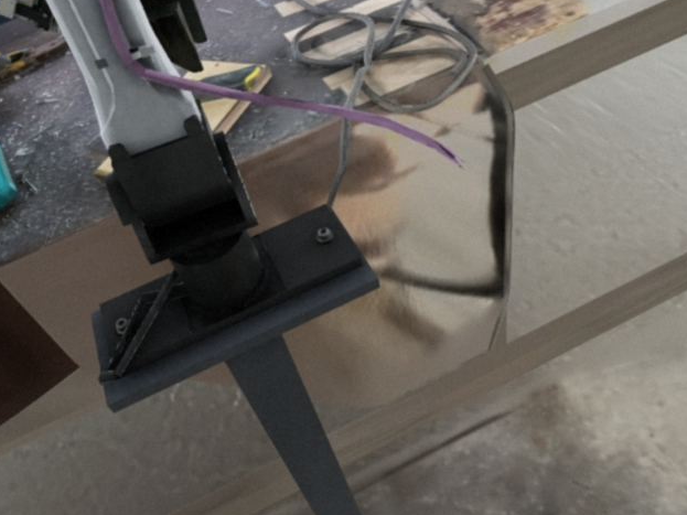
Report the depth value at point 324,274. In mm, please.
493

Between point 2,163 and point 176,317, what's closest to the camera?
point 176,317

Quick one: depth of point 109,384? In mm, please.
473

